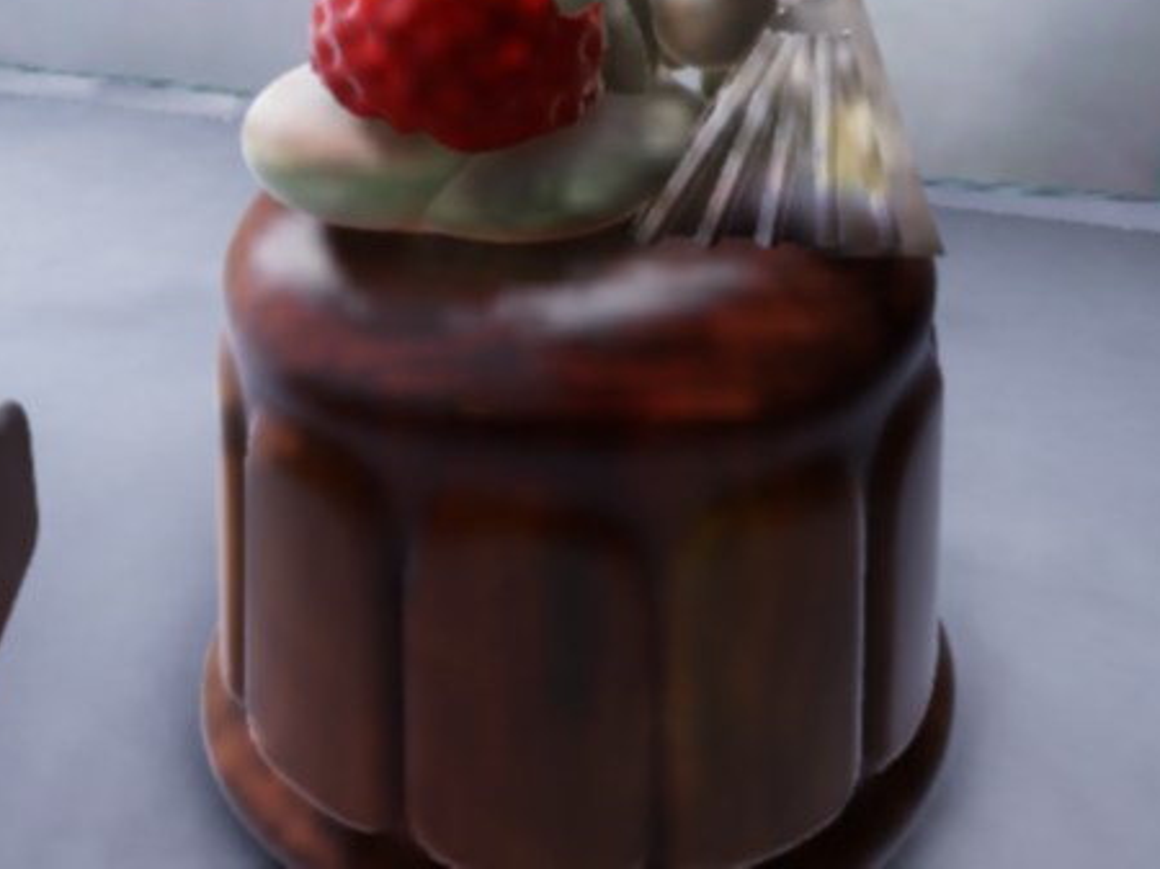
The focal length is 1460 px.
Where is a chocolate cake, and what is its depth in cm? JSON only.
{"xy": [496, 429], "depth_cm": 8.3}
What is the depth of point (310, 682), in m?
0.100
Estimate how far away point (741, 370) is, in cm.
8.5
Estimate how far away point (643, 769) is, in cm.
9.4
